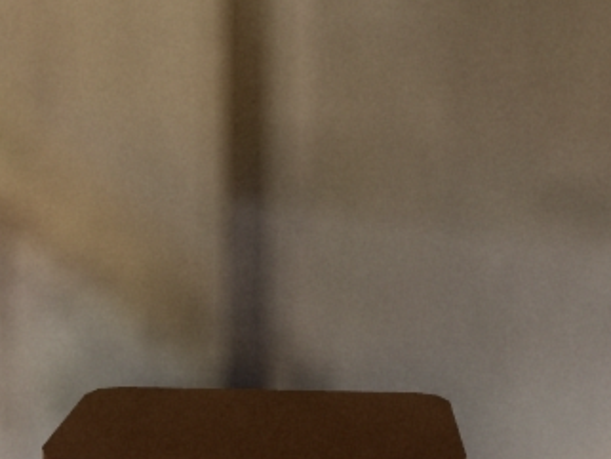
- How far back from the lens is the spot at pixel 328,454?
A: 24 mm B: 186 mm C: 94 mm D: 48 mm
- C
- What's the camera depth reading for the spot at pixel 303,418?
A: 33 mm B: 71 mm C: 48 mm D: 104 mm
- D
- Find the distance between the spot at pixel 364,452 and the camera.
A: 270 mm B: 95 mm C: 160 mm D: 56 mm
- B
- Guess how far the spot at pixel 410,418 is from the lens.
A: 48 mm B: 71 mm C: 32 mm D: 104 mm
- D
- I want to know how far the spot at pixel 410,418 is from the spot at pixel 328,454. In mm, please.
- 13 mm.
- How distant is the spot at pixel 364,452 from the spot at pixel 303,418? In mm, please.
- 11 mm.
